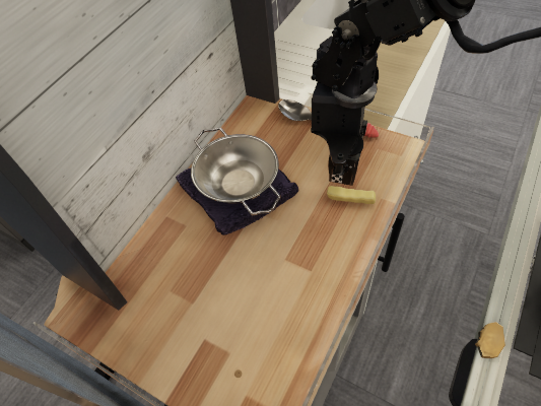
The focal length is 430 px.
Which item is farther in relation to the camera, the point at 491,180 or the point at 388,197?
the point at 491,180

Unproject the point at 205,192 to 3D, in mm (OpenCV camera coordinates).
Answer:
(-71, -12, 460)

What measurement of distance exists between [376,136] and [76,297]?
39.5cm

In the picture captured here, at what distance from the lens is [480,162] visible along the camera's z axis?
1.253 m

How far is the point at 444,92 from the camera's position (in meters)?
1.434

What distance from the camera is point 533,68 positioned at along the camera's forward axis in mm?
1464

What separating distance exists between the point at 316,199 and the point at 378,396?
2.036ft

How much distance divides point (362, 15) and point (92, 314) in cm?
37.4

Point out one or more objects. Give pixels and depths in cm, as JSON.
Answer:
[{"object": "yellow stick", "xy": [349, 197], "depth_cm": 47.8}, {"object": "silver metal bowl", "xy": [230, 175], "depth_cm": 50.9}, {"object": "spoon", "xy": [294, 111], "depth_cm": 57.7}]

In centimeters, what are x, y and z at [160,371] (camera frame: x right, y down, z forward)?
(-10.3, 15.8, 39.4)

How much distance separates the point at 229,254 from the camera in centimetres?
46.1

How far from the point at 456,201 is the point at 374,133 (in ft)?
2.488

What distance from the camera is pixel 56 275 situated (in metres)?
1.153

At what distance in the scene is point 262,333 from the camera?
16.06 inches

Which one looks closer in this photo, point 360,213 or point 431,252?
point 360,213

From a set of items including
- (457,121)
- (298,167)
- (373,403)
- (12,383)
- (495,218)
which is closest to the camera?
(298,167)

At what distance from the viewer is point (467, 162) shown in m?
1.257

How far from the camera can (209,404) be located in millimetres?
375
